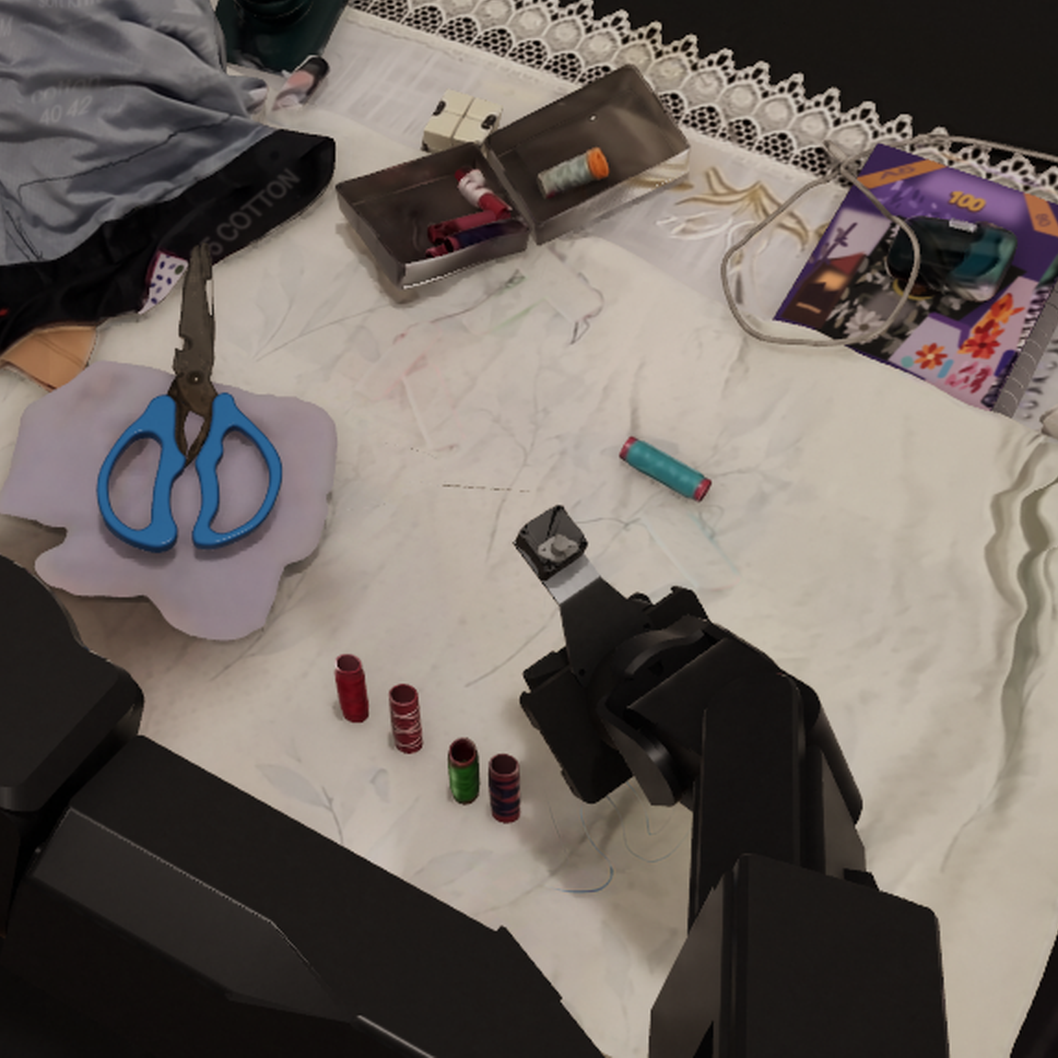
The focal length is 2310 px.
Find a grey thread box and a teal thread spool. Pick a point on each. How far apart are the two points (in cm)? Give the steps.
Grey thread box: pixel (631, 153), depth ≈ 149.6 cm
Teal thread spool: pixel (644, 459), depth ≈ 136.2 cm
Gap across the image ≈ 20.2 cm
Depth gap = 149.6 − 136.2 = 13.4 cm
Distance = √(gap across the image² + depth gap²) = √(20.2² + 13.4²) = 24.2 cm
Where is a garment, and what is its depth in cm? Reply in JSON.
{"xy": [105, 262], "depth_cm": 144.3}
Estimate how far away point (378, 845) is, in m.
1.250
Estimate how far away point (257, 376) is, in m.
1.421
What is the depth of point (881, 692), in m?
1.290
